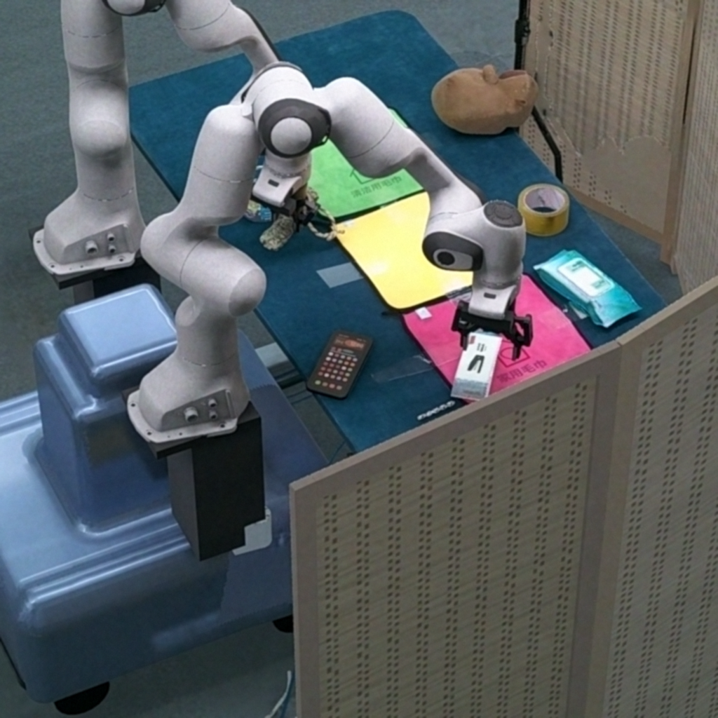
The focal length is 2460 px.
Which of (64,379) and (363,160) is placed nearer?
(363,160)

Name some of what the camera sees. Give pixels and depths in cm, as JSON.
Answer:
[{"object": "yellow tape roll", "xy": [553, 195], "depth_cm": 489.3}, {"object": "rope", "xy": [279, 229], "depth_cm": 476.1}, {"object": "teal wet wipes pack", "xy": [608, 303], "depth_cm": 466.2}, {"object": "brown rounded toy", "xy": [517, 91], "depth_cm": 501.3}, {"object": "black rectangular slab", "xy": [353, 350], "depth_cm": 461.4}, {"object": "white box", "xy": [480, 367], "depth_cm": 452.6}]

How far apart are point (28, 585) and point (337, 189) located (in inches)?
39.78

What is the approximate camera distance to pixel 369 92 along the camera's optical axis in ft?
13.603

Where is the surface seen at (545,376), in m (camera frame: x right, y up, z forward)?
(0.244, -0.023, 3.222)

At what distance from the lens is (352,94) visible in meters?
4.115

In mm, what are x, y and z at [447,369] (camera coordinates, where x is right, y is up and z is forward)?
(166, -20, 4587)

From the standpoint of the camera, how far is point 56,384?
15.237 ft

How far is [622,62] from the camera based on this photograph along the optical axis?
5630 millimetres

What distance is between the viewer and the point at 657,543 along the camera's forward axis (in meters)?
3.674

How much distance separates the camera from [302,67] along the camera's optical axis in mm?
5249

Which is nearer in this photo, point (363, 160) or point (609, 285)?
point (363, 160)

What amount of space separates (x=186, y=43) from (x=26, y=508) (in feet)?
3.281

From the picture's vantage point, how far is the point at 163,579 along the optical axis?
4.715 meters

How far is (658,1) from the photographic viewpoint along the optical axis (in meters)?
5.448

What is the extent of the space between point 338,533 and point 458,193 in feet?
4.161

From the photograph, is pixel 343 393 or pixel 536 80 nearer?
pixel 343 393

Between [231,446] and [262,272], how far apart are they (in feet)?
1.403
